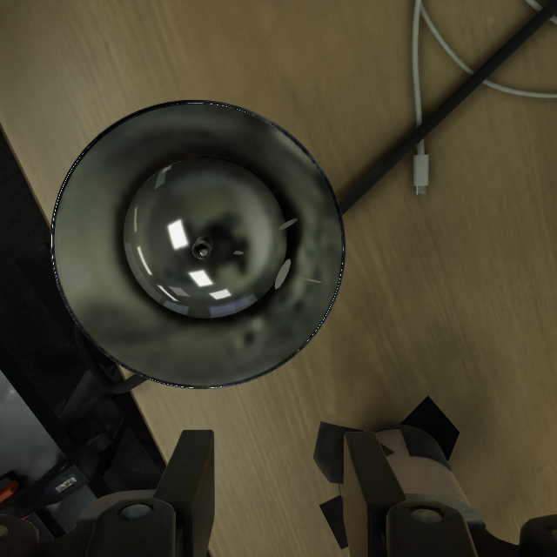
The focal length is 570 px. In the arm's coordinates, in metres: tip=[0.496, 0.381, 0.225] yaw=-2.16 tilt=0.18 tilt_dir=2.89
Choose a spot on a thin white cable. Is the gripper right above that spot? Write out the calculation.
Thin white cable: pixel (441, 41)
Spot straight below the gripper: (255, 242)
Offset right in the picture ~ 0.127 m
Offset up in the picture ~ 0.139 m
Picture right, in the arm's axes = (cos(yaw), sin(yaw)) = (cos(-2.16), sin(-2.16)) = (-0.556, -0.831)
Picture up, in the arm's axes = (-sin(yaw), cos(yaw)) = (0.831, -0.556)
Move = offset right * picture right + offset up * picture up = 0.127 * (-0.556, -0.831) + 0.139 * (0.831, -0.556) = (0.045, -0.183) m
New position = tip + move = (0.496, 0.381) + (0.045, -0.183) = (0.541, 0.198) m
Distance to move = sqrt(0.045**2 + (-0.183)**2) = 0.188 m
Lined up (within 0.02 m)? 0.188 >= 0.02, so no
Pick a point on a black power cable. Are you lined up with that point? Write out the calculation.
Black power cable: pixel (422, 132)
Spot straight below the gripper: (255, 242)
Offset right in the picture ~ 0.115 m
Offset up in the picture ~ 0.078 m
Picture right, in the arm's axes = (cos(yaw), sin(yaw)) = (cos(-2.16), sin(-2.16)) = (-0.556, -0.831)
Picture up, in the arm's axes = (-sin(yaw), cos(yaw)) = (0.831, -0.556)
Move = offset right * picture right + offset up * picture up = 0.115 * (-0.556, -0.831) + 0.078 * (0.831, -0.556) = (0.001, -0.139) m
New position = tip + move = (0.496, 0.381) + (0.001, -0.139) = (0.497, 0.242) m
Distance to move = sqrt(0.001**2 + (-0.139)**2) = 0.139 m
Lined up (within 0.02 m)? 0.139 >= 0.02, so no
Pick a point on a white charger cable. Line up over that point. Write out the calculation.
White charger cable: pixel (415, 77)
Spot straight below the gripper: (255, 242)
Offset right in the picture ~ 0.111 m
Offset up in the picture ~ 0.115 m
Picture right, in the arm's axes = (cos(yaw), sin(yaw)) = (cos(-2.16), sin(-2.16)) = (-0.556, -0.831)
Picture up, in the arm's axes = (-sin(yaw), cos(yaw)) = (0.831, -0.556)
Move = offset right * picture right + offset up * picture up = 0.111 * (-0.556, -0.831) + 0.115 * (0.831, -0.556) = (0.034, -0.156) m
New position = tip + move = (0.496, 0.381) + (0.034, -0.156) = (0.530, 0.225) m
Distance to move = sqrt(0.034**2 + (-0.156)**2) = 0.160 m
Lined up already (within 0.02 m)? 0.160 >= 0.02, so no
